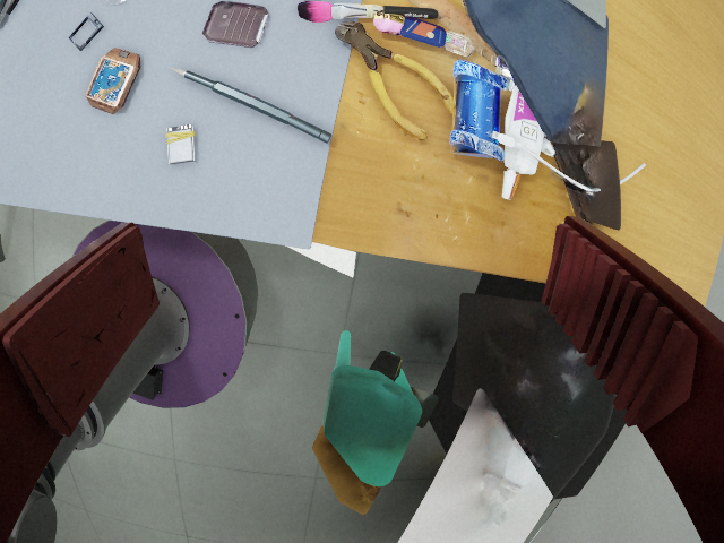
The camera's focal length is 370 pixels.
Operator: Could you tell me the side and height adjustment to line the gripper up with the pink brush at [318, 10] (centimeters)? Positive means right and up.
Robot: -2.8, +10.9
Operator: Could you tell me the side and height adjustment to line the gripper up with the precision screwdriver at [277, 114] (centimeters)? Count right and up as positive.
Robot: -5.8, +2.1
Operator: Could you tell me the side and height adjustment to line the gripper up with the silver battery at [178, 151] (centimeters)? Use signs: + is right and up.
Robot: -14.1, +0.0
Operator: Could you tell me the side and height adjustment to line the gripper up with the blue cylinder at [472, 120] (centimeters)? Count right and up as positive.
Robot: +9.5, +1.8
Operator: Could you tell me the side and height adjustment to line the gripper up with the yellow handled pliers at [344, 29] (centimeters)? Use signs: + is right and up.
Robot: -0.6, +9.0
Operator: Could you tell me the side and height adjustment to line the gripper up with the spot at pixel [125, 88] (centimeters)? Use signs: + is right and up.
Robot: -18.8, +6.0
Operator: What move in the gripper's own frame would carry the fingertips to the spot at pixel [477, 49] (centimeters)? Use signs: + is right and up and forward.
Robot: +11.2, +8.3, +26.5
